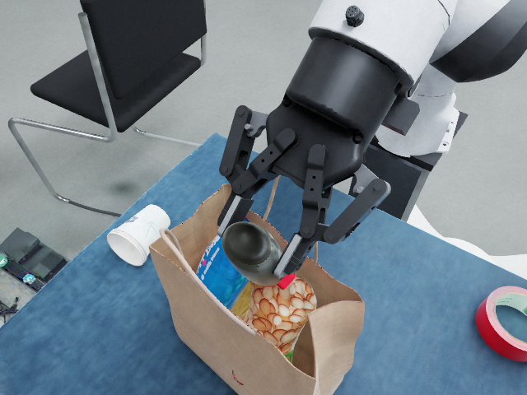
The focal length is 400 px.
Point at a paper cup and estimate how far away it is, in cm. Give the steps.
Location: (122, 241)
Edge pixels: (107, 234), (143, 263)
Apparent size = sqrt((143 - 107)**2 + (263 - 234)**2) = 46 px
Physical size ~ 7.4 cm
Distance from the camera = focal length * physical size / apparent size = 400 * 7.4 / 46 = 64.3 cm
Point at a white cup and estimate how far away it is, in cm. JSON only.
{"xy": [148, 220], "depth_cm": 67.5}
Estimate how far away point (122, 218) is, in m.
0.751
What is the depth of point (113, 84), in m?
1.135
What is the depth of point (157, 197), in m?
0.782
